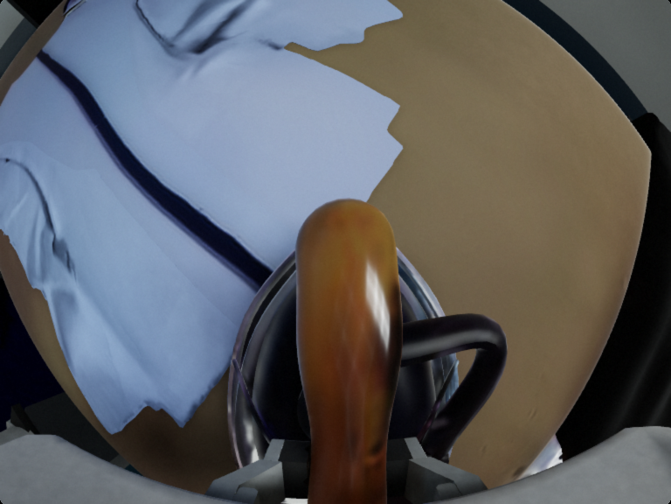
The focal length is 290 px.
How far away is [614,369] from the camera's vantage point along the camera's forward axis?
260 millimetres

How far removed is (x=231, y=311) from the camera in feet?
0.681

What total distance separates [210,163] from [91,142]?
0.169m

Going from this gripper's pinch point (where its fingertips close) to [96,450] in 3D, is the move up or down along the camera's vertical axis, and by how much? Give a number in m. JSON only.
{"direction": "down", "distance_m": 0.219}

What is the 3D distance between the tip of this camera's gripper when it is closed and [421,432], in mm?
44

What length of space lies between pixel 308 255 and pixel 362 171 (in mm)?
149

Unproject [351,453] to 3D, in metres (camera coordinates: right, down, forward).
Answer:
(0.005, 0.057, 0.068)

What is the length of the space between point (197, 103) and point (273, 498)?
287 mm

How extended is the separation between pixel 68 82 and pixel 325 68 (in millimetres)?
372

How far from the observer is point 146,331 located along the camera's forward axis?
203 mm

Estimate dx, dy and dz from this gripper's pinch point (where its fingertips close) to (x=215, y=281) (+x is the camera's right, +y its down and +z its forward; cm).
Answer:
(-9.6, -5.6, 11.6)

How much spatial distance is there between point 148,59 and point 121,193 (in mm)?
166

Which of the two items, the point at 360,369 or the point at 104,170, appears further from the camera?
the point at 104,170

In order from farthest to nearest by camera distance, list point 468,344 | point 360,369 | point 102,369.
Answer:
point 102,369 → point 468,344 → point 360,369

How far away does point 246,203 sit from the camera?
214 millimetres

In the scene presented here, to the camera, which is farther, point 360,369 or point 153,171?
point 153,171

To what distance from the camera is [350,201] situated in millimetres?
92

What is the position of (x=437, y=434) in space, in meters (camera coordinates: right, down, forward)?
(0.046, 0.082, 0.106)

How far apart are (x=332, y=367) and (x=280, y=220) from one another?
15.6cm

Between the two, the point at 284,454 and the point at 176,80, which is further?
the point at 176,80

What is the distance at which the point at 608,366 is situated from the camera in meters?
0.263

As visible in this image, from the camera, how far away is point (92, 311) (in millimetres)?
201

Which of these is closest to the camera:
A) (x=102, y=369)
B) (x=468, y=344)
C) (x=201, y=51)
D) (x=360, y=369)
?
(x=360, y=369)

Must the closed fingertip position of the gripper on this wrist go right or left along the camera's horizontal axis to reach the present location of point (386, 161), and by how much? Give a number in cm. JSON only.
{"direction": "right", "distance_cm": 3.7}

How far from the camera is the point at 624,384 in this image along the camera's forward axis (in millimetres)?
254

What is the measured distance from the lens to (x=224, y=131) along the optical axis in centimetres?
21.9

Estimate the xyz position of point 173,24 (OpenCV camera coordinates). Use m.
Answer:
(-0.194, -0.272, 0.230)
